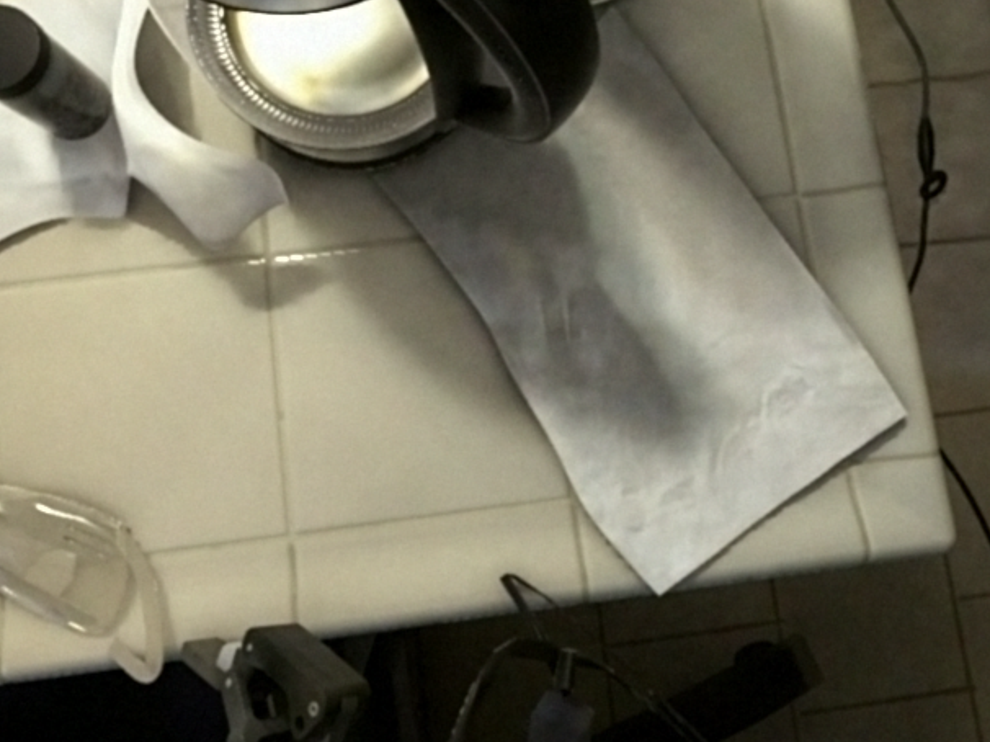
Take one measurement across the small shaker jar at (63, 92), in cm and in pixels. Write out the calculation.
True span ~ 4.1 cm
Opposite edges: (37, 125), (86, 65)
Apparent span = sqrt((86 - 37)**2 + (125 - 65)**2) = 77 px
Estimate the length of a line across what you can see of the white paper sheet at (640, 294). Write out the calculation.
True span ~ 16.8 cm
Opposite edges: (518, 384), (760, 207)
Apparent span = sqrt((760 - 518)**2 + (384 - 207)**2) = 300 px
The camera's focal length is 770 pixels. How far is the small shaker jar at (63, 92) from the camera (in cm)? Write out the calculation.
Distance from the camera = focal length * true span / apparent span = 770 * 4.1 / 77 = 41.0 cm
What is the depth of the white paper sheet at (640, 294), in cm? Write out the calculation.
Distance from the camera = focal length * true span / apparent span = 770 * 16.8 / 300 = 43.1 cm
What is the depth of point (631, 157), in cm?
44.5
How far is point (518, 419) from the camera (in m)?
0.428
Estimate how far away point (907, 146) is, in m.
1.434
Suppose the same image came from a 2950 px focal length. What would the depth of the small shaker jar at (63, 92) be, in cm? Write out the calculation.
Distance from the camera = focal length * true span / apparent span = 2950 * 4.1 / 77 = 157.1 cm
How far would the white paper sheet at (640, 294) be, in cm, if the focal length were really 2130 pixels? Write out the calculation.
Distance from the camera = focal length * true span / apparent span = 2130 * 16.8 / 300 = 119.3 cm
